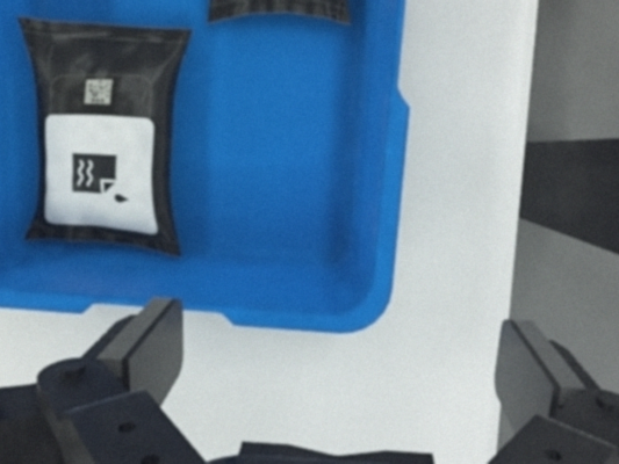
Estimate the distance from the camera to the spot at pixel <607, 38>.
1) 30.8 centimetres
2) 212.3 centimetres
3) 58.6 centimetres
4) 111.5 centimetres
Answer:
4
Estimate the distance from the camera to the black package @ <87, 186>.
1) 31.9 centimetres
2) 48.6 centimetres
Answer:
1
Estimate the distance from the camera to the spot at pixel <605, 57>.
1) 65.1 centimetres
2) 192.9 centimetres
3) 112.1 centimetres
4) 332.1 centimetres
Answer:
3
